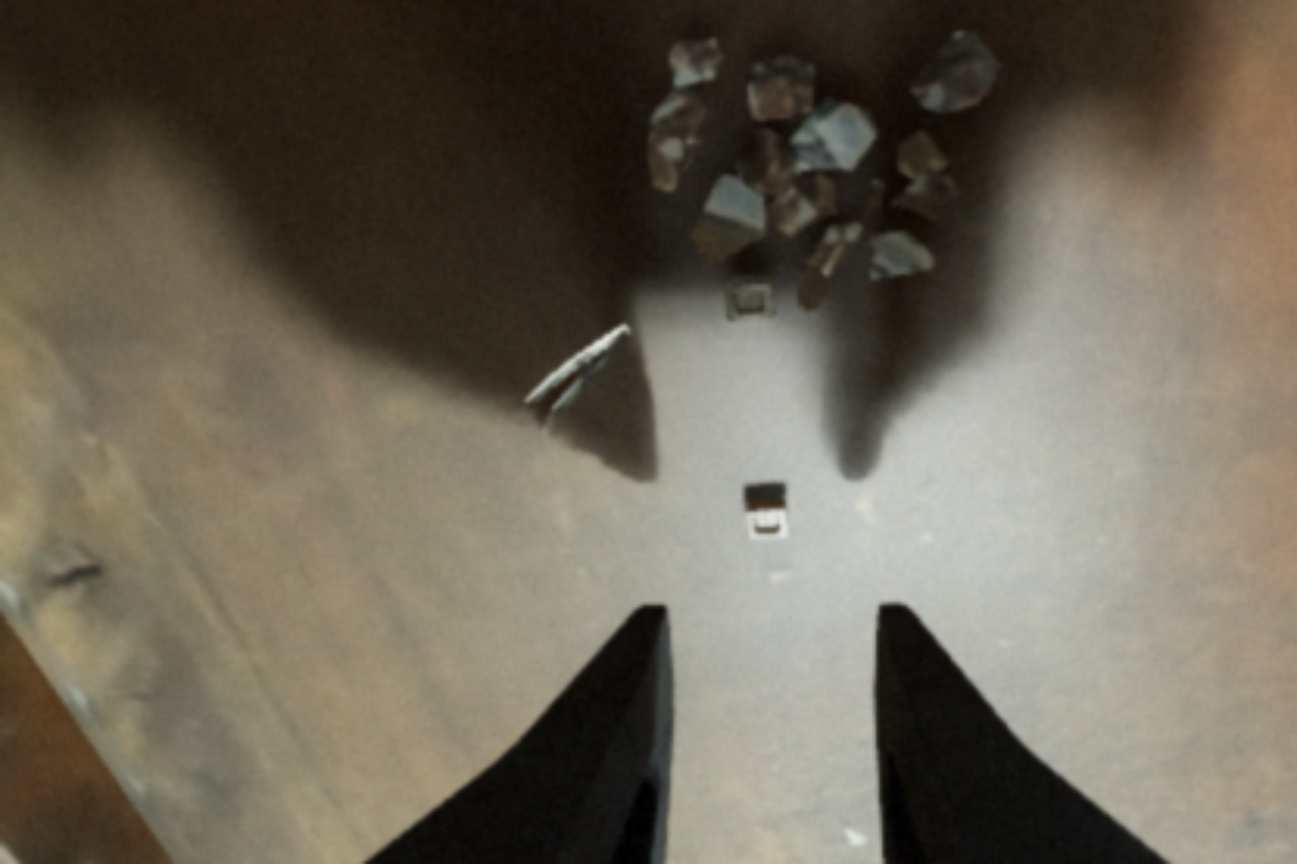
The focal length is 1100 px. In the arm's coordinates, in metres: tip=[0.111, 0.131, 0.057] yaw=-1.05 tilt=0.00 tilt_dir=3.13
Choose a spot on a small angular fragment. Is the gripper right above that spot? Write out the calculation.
Small angular fragment: at (949, 79)
Where the gripper would land: (775, 526)
Gap right in the image ≈ 0.017 m
Gap up in the image ≈ 0.055 m
Image right, in the arm's axes = (cos(yaw), sin(yaw)) = (cos(-1.05), sin(-1.05)) = (0.498, -0.867)
Image up, in the arm's axes = (-sin(yaw), cos(yaw)) = (0.867, 0.498)
Move = gap right · image right + gap up · image up = 0.017 · (0.498, -0.867) + 0.055 · (0.867, 0.498) = (0.056, 0.013) m
Target = tip + move = (0.111, 0.131) + (0.056, 0.013) = (0.167, 0.144) m
Length of the move = √(0.056² + 0.013²) = 0.057 m
Lined up (within 0.02 m)? 0.057 ≥ 0.02, so no
